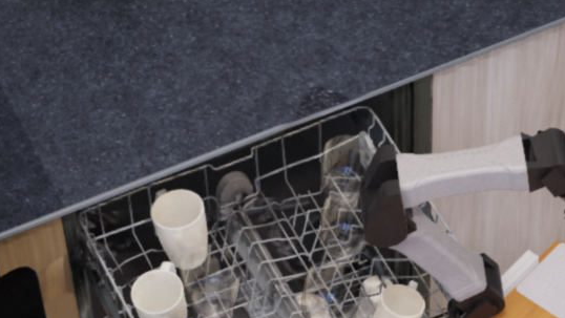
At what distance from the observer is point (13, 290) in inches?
143.87

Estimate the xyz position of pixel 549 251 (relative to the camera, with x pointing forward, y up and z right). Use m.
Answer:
(3.783, -0.143, 0.413)

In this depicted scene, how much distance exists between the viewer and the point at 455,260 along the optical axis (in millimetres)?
3582

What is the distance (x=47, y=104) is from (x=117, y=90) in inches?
4.39

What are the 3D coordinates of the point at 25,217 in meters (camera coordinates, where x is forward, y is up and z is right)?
(3.730, -0.090, -0.391)

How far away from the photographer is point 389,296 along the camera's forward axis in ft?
12.605

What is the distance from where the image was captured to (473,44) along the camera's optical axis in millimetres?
3912

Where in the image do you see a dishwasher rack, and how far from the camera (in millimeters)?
(278, 293), 3937 millimeters

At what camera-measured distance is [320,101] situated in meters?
3.851

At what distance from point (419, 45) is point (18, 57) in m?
0.644

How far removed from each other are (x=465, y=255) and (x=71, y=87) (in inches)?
28.07

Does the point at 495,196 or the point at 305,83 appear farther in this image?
the point at 495,196

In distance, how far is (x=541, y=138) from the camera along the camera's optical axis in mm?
3433

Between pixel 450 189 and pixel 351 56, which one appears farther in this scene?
pixel 351 56

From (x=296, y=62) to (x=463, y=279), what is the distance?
19.86 inches

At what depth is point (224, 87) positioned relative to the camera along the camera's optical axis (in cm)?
387.6

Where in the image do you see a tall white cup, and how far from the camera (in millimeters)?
(176, 227), 3980 millimeters

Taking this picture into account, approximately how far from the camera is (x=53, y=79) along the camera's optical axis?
3.901 metres

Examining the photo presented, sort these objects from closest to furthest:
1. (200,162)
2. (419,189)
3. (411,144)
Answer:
1. (419,189)
2. (200,162)
3. (411,144)
